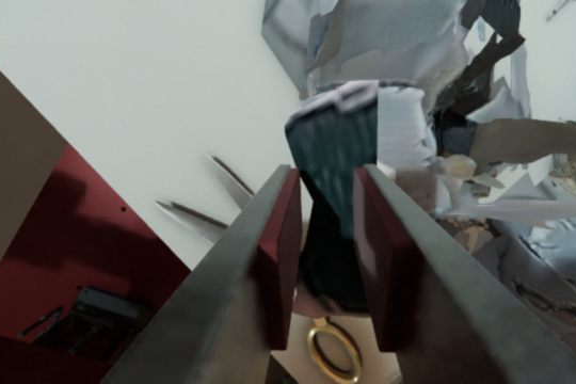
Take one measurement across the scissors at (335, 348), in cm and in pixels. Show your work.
Physical size: about 3.3 cm
Edge pixels: (318, 366), (347, 338)
Apparent size = sqrt((347 - 318)^2 + (366 - 338)^2) = 40 px
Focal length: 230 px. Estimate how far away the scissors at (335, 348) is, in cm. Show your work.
Depth = focal length * physical size / apparent size = 230 * 3.3 / 40 = 19.0 cm
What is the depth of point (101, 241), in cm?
60.1
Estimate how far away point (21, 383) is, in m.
0.199
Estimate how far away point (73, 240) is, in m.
0.586
